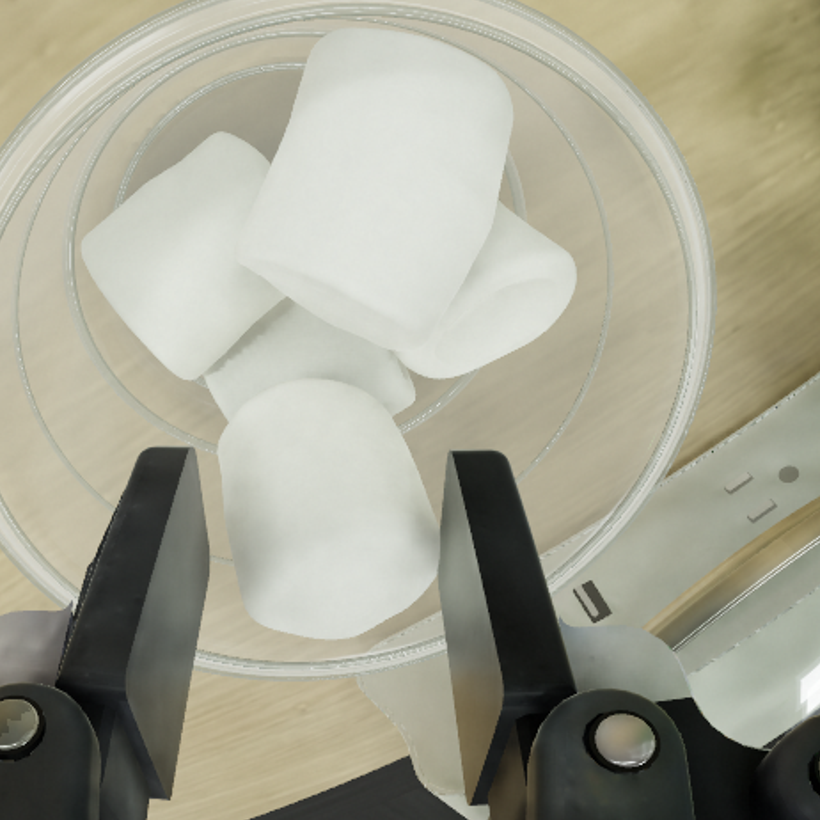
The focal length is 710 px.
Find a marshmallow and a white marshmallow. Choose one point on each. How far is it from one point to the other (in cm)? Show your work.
Marshmallow: at (345, 496), depth ≈ 8.7 cm
White marshmallow: at (339, 222), depth ≈ 7.0 cm
Gap across the image ≈ 3.0 cm
Depth gap = 8.7 - 7.0 = 1.7 cm
Distance = √(gap across the image² + depth gap²) = √(3.0² + 1.7²) = 3.4 cm
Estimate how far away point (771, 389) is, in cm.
17.2
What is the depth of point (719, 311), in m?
0.155
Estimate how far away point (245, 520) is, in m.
0.093
